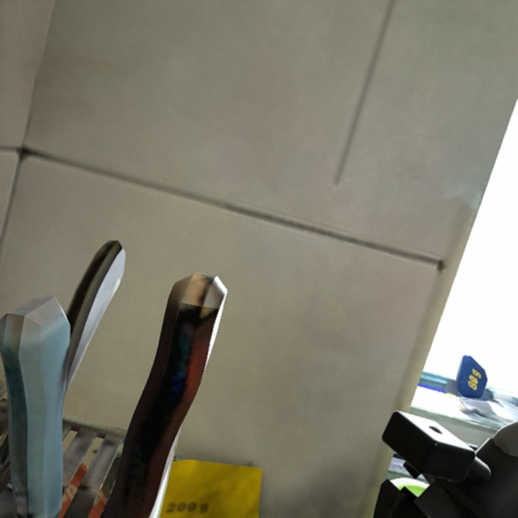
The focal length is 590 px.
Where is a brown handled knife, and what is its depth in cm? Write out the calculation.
Location: (155, 430)
Opposite edges: (142, 391), (190, 406)
Apparent size = √((190 - 142)² + (406 - 391)²) = 50 px
Physical size ≈ 1.9 cm
Depth = focal length · physical size / apparent size = 590 · 1.9 / 50 = 22.4 cm
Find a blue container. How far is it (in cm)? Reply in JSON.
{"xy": [475, 379], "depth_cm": 122.1}
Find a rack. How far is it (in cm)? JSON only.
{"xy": [86, 435], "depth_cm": 33.3}
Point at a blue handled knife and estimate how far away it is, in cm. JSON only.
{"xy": [34, 478], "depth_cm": 22.0}
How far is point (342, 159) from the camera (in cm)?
51.1
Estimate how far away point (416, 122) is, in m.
0.51
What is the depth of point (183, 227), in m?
0.52
